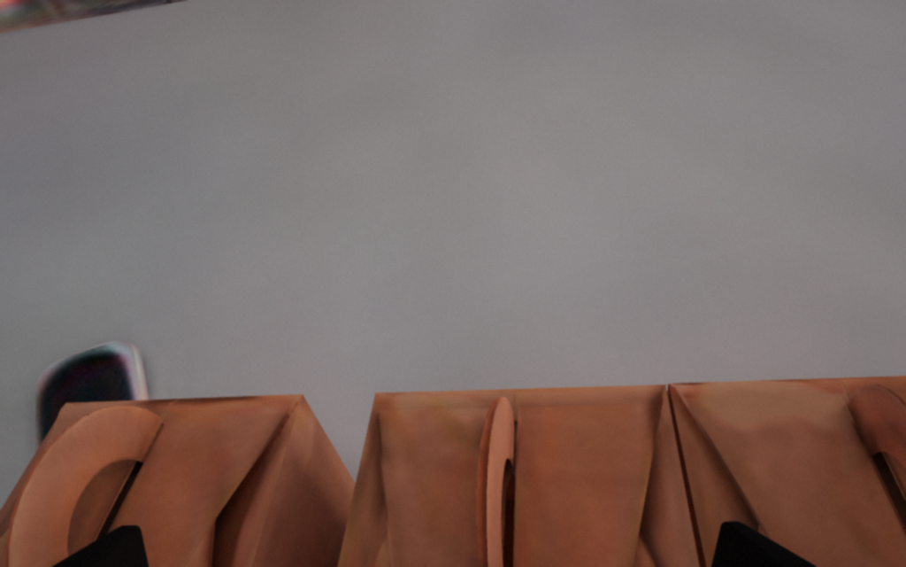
Measured at the fingertips, my distance to the surface at (737, 391) is 4.6 inches.
The lateral offset of the surface at (725, 383) from the gripper fingertips is 3.5 inches right.
The surface at (442, 507) lies roughly 2.6 inches from the fingertips.
